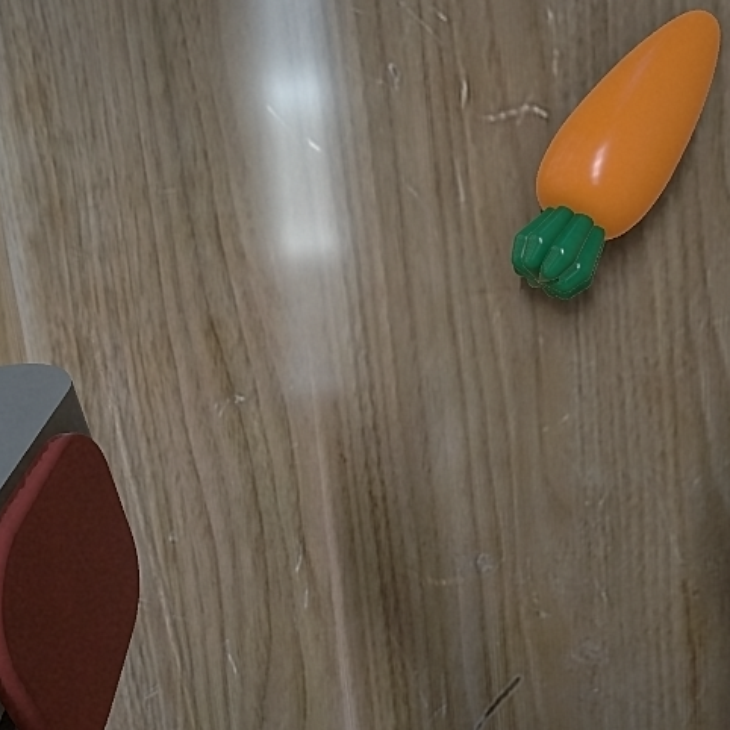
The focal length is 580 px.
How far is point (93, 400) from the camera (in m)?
0.222
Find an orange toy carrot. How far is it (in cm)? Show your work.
Position in the image: (632, 108)
Endpoints: (523, 276), (716, 20)
Size in the image = √((716 - 523)² + (276 - 20)²) = 321 px
Physical size ≈ 9.1 cm
Distance = focal length × physical size / size in the image = 580 × 9.1 / 321 = 16.4 cm
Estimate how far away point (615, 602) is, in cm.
22.3
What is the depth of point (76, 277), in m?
0.214
